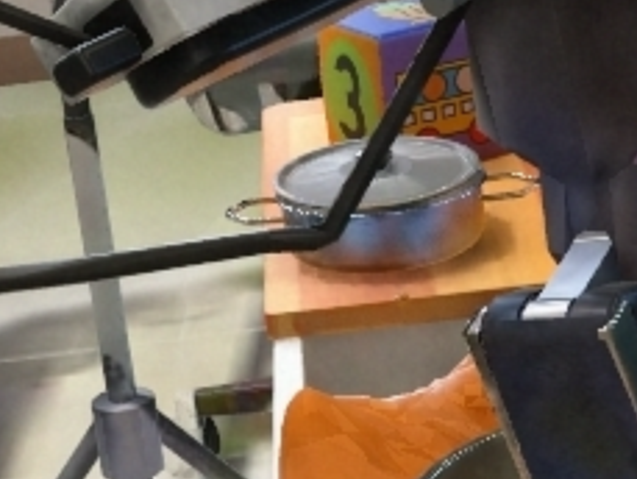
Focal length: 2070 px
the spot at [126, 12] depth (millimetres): 414
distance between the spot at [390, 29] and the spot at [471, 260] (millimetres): 174
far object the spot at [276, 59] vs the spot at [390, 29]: spot at [276, 59]
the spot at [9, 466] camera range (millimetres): 2281
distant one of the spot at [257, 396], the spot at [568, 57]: spot at [257, 396]
